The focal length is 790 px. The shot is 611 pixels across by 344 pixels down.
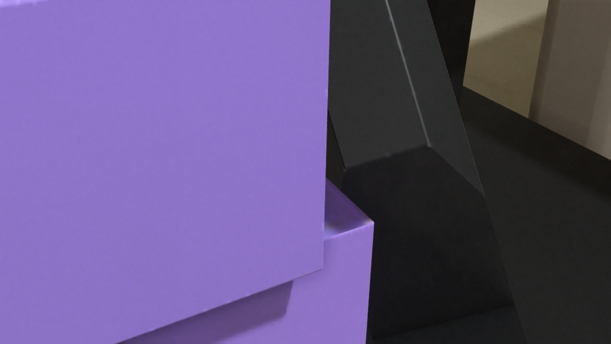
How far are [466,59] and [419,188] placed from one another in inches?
15.37

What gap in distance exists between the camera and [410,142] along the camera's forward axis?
0.401 m

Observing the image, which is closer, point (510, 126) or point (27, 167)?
point (27, 167)

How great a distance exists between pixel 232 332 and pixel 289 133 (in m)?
0.062

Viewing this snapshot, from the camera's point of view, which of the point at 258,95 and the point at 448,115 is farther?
the point at 448,115

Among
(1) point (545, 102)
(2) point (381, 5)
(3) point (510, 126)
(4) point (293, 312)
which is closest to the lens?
(4) point (293, 312)

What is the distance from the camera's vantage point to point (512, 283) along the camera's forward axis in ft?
2.477

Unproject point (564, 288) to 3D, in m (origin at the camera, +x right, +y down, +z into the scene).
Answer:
(0.245, 0.110, 0.751)

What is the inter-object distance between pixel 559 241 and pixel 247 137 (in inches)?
28.14

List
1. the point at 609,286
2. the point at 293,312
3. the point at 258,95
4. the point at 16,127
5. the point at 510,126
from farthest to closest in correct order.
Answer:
the point at 510,126, the point at 609,286, the point at 293,312, the point at 258,95, the point at 16,127

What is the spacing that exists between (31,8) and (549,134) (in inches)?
37.21

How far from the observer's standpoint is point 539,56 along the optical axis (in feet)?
3.500

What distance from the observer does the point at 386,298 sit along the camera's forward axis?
0.452 m

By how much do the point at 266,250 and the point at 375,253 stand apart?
10.54 inches

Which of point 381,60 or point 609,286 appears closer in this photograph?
point 381,60

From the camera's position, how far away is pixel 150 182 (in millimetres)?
149

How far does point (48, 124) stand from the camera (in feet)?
0.436

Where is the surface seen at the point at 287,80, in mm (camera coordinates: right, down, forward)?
(-3, -18, 154)

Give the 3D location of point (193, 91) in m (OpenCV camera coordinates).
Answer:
(-0.020, -0.015, 0.145)

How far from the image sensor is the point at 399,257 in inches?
17.22

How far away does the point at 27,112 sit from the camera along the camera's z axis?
0.130m

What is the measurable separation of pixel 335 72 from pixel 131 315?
0.856 feet

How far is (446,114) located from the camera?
41.1 centimetres
